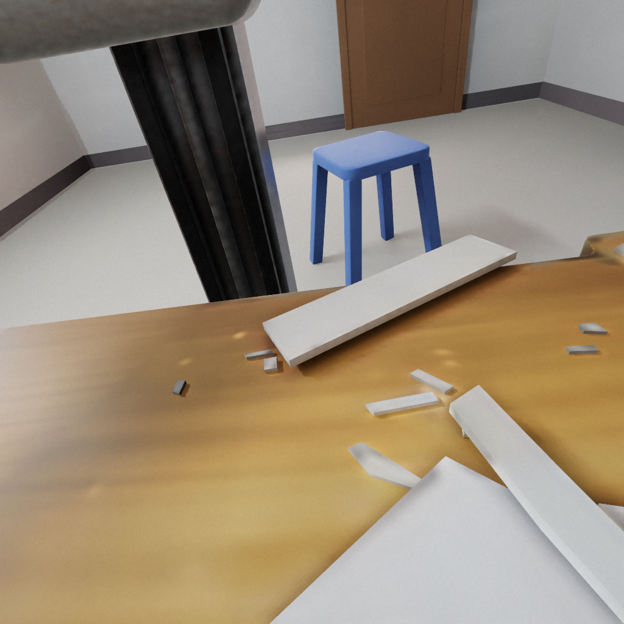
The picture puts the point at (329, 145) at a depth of 50 inches.
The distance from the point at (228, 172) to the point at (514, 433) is 14 inches.
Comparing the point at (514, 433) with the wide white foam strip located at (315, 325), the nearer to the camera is the point at (514, 433).
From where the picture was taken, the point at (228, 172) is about 14 inches away.
